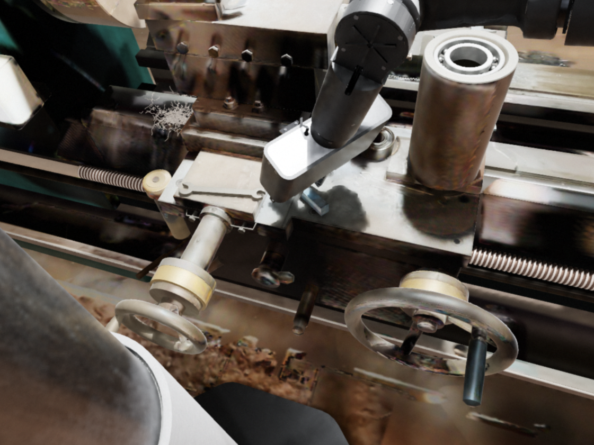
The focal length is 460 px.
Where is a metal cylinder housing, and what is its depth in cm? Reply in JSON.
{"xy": [477, 102], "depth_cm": 46.2}
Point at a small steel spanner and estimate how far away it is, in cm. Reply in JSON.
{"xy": [252, 193], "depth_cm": 60.5}
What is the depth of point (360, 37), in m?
0.333
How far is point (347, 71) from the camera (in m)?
0.367
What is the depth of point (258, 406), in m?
1.131
